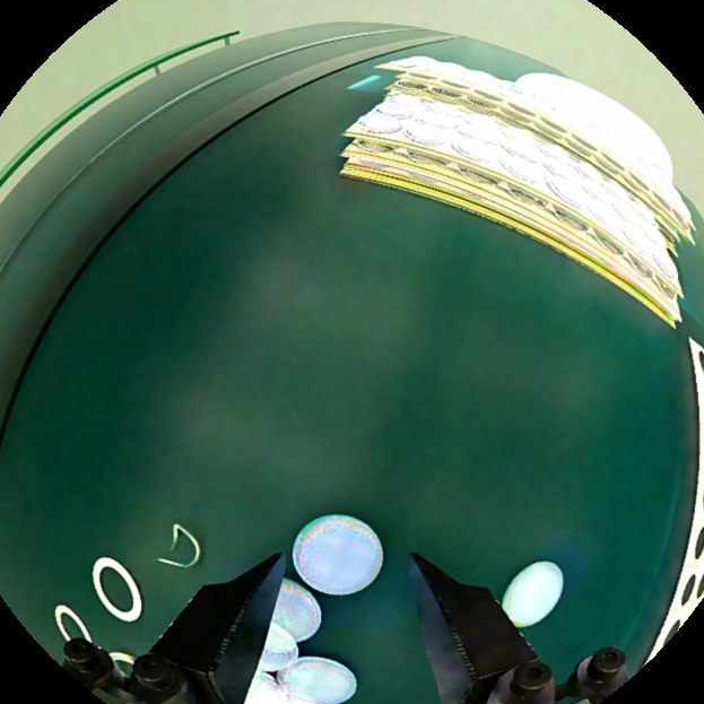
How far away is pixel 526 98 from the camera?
0.180 m

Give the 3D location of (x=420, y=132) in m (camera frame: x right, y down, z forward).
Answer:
(0.046, -0.147, 0.155)

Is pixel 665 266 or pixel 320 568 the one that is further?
pixel 665 266

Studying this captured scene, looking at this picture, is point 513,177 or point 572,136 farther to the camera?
point 572,136

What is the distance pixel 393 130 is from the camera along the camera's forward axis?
0.536 feet

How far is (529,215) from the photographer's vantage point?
0.146 m

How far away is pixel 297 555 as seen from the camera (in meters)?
0.085

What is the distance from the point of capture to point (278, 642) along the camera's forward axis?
0.216 feet

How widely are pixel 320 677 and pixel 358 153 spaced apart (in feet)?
0.899

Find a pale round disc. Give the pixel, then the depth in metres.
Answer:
(329, 542), 0.086 metres

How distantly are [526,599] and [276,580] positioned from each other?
0.098m

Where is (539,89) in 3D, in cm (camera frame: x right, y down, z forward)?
(27.1, -38.1, 23.9)

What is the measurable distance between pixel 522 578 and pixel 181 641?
0.388 ft

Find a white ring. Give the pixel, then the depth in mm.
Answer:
[98, 565], 75 mm

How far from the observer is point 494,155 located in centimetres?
14.9

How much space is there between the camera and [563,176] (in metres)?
0.151

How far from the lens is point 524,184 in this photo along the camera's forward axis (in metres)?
0.143

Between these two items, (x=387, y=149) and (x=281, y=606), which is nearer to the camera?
(x=281, y=606)

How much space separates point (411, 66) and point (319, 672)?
0.424 meters
